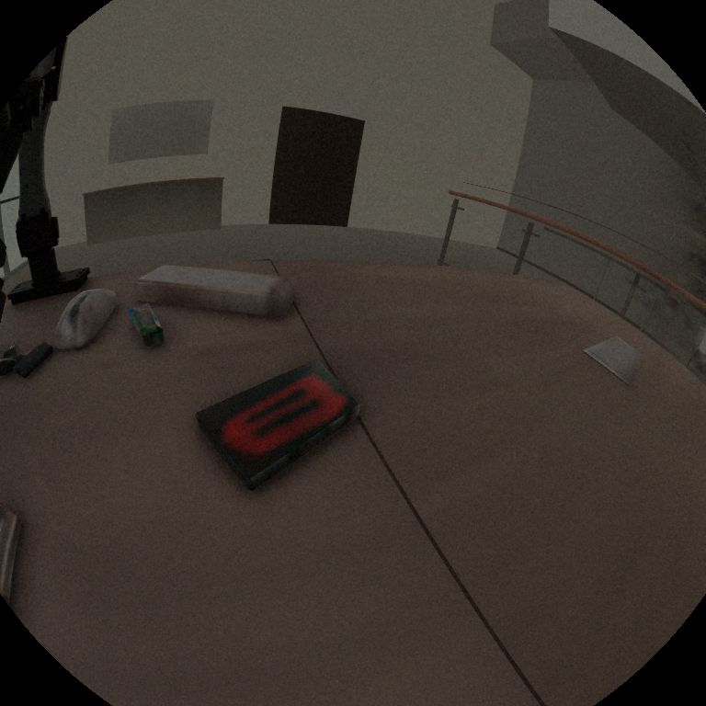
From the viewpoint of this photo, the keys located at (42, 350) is 215 millimetres away.
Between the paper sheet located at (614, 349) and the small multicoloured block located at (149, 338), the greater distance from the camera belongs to the paper sheet.
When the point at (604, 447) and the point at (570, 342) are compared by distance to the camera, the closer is the point at (604, 447).
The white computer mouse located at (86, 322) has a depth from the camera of 258 millimetres.
